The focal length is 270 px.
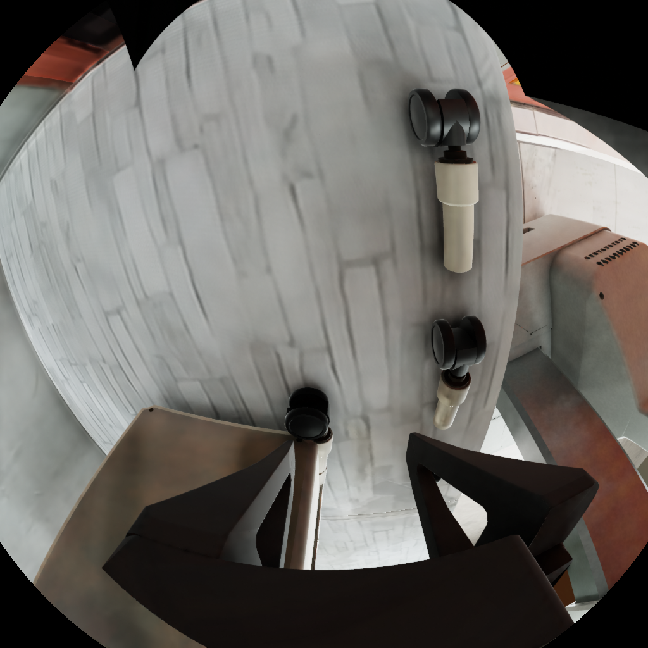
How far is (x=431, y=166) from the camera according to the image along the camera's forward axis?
115 millimetres

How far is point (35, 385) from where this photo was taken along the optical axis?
0.208m

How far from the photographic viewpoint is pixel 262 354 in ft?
0.577

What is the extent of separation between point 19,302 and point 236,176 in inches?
13.54

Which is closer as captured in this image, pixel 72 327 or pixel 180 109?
pixel 180 109

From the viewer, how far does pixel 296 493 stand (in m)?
0.140

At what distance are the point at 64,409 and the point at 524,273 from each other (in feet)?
2.486

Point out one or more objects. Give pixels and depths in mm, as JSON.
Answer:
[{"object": "caster wheel", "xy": [435, 130], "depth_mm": 85}]

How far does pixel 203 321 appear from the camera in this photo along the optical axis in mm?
168

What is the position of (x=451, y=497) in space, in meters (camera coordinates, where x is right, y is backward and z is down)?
(0.162, -0.267, 0.220)

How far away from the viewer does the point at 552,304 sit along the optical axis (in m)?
0.371

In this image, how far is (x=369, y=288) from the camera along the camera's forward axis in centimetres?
14.9

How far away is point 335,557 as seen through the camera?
0.395 meters

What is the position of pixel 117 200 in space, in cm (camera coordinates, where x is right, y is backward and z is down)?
(-13.9, -13.0, -8.3)

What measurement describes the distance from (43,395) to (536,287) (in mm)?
796

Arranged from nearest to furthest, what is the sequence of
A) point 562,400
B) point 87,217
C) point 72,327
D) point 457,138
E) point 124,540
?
1. point 124,540
2. point 457,138
3. point 87,217
4. point 72,327
5. point 562,400

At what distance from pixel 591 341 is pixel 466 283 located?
1.220 ft

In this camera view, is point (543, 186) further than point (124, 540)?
Yes
